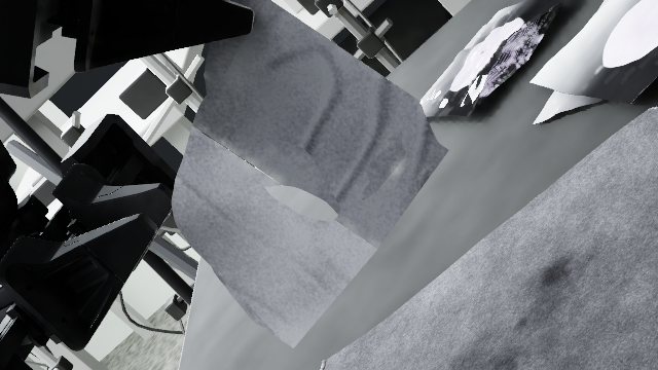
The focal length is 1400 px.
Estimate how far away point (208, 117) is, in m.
0.638
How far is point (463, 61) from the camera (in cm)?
116.3
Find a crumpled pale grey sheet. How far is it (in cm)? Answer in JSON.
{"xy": [278, 272], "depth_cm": 67.4}
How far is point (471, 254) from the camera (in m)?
0.898
